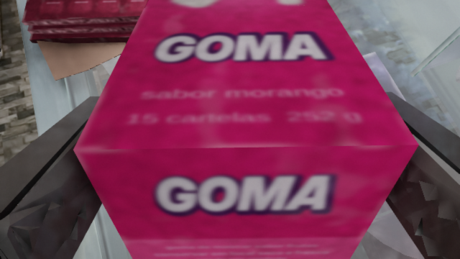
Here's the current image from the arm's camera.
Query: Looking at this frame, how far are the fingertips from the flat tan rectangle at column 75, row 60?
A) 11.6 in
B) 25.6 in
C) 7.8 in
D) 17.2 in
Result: C
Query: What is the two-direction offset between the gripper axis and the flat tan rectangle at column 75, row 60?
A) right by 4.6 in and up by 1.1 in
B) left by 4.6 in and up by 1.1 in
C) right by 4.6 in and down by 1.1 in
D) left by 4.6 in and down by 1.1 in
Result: D
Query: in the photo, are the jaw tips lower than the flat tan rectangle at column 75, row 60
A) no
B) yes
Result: B
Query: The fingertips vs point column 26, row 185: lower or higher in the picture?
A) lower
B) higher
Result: B
